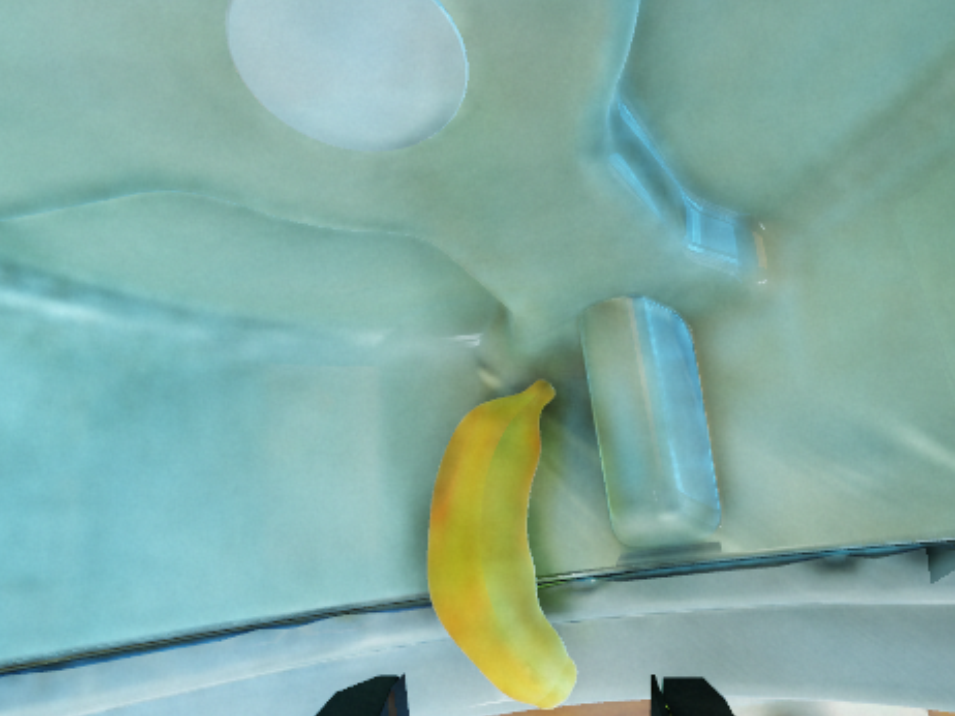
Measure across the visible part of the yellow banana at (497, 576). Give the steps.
Actual size ≈ 7.9 cm
Endpoints: (485, 403), (507, 697)
Apparent size = sqrt((507 - 485)^2 + (697 - 403)^2) = 295 px
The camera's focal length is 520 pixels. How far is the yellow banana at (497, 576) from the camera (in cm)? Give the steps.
Distance from the camera = focal length * actual size / apparent size = 520 * 7.9 / 295 = 13.9 cm
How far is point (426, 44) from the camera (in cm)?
6.5
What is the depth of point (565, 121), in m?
0.080
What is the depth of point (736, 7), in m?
0.082
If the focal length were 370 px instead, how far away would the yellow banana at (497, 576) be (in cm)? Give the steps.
Distance from the camera = focal length * actual size / apparent size = 370 * 7.9 / 295 = 9.9 cm
